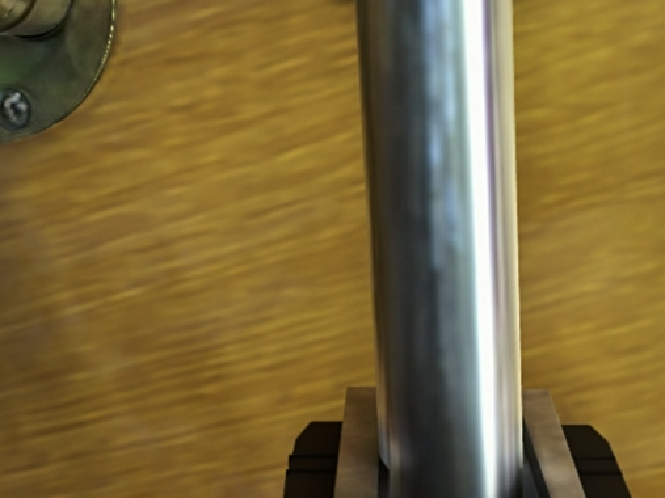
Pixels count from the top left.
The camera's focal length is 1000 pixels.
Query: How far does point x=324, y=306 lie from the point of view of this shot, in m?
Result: 0.177
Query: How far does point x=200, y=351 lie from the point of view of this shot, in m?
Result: 0.182
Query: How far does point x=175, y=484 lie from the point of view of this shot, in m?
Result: 0.189
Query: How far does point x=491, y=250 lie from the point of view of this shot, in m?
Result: 0.112
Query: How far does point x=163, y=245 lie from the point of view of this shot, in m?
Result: 0.179
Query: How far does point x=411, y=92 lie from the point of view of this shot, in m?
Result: 0.108
